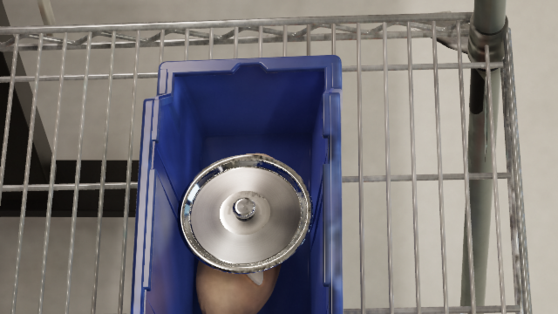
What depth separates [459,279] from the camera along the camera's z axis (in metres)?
2.112

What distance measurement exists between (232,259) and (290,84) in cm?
15.6

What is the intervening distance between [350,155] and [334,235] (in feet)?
3.402

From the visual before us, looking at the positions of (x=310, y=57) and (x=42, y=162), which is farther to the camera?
(x=42, y=162)

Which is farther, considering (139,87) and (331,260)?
(139,87)

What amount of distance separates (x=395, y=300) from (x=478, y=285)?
33.5cm

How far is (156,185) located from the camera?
121.5cm

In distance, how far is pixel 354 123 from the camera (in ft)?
7.346

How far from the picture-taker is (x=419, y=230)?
84.69 inches

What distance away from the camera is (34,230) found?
86.05 inches

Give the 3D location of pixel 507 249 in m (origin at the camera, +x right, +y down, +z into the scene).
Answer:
(0.275, 0.112, 2.129)

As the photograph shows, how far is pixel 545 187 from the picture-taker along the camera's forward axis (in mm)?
2172

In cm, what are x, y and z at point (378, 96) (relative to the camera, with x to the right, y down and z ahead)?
(12.7, -7.7, 225.9)

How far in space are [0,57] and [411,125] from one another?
636 mm

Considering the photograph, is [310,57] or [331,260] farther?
[310,57]

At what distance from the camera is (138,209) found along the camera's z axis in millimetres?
1201

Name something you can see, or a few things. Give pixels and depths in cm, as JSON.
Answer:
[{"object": "silver pot lid", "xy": [255, 195], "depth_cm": 128.8}]

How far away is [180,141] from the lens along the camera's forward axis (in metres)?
1.324
